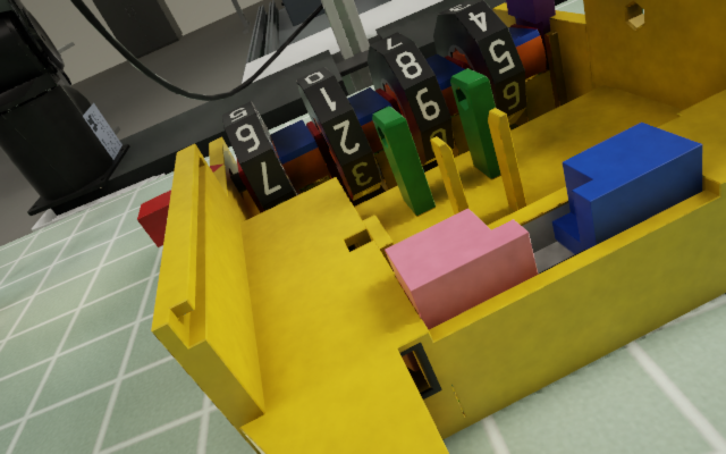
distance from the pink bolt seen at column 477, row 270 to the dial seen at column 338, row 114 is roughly 120mm
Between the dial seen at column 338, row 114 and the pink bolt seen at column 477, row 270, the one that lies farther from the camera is the dial.
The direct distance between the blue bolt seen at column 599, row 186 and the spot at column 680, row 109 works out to 93mm.
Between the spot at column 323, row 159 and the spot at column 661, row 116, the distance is 141mm.
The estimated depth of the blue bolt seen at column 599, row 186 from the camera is 128mm.
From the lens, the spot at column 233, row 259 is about 166mm away.
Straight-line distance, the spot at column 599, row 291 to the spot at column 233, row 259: 112mm.
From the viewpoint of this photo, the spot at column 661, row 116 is 191mm away.
